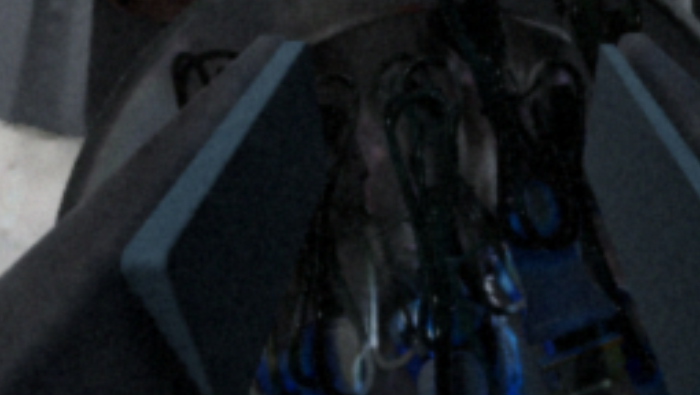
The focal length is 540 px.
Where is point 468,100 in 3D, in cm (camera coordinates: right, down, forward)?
(5.8, -4.8, 25.3)

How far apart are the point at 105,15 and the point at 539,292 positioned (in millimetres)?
579

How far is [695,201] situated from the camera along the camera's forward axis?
0.040 meters

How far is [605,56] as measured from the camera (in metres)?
0.064

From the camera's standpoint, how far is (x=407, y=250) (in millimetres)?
251

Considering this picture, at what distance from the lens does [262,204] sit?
59mm

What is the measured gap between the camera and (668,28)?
0.204 m

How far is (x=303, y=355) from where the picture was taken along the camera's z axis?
216mm

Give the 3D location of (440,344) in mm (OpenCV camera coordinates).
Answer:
(32, 49, 185)

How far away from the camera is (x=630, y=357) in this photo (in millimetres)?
189

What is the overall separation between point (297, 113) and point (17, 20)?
675mm

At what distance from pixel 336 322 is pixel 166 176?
175 millimetres

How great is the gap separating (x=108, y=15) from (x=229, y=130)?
0.634 meters

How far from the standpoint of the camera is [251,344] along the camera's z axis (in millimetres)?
57
